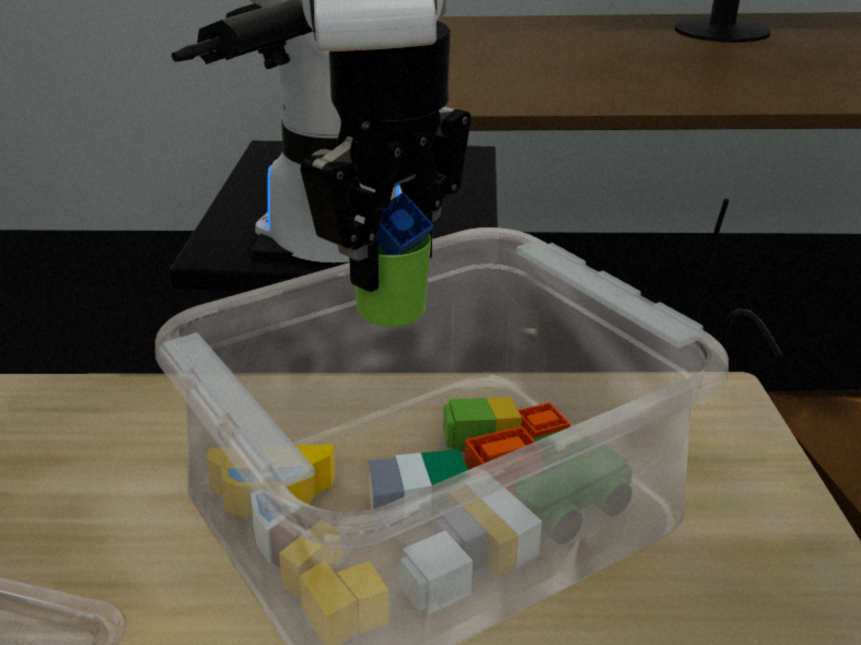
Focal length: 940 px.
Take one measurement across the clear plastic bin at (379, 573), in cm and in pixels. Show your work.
True size ~ 34.7 cm
Opposite edges: (213, 533), (658, 302)
Size in the image = sqrt((658 - 213)**2 + (533 - 302)**2) = 501 px
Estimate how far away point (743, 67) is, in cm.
183.4
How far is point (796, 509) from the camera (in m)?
0.696
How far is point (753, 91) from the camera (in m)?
1.697
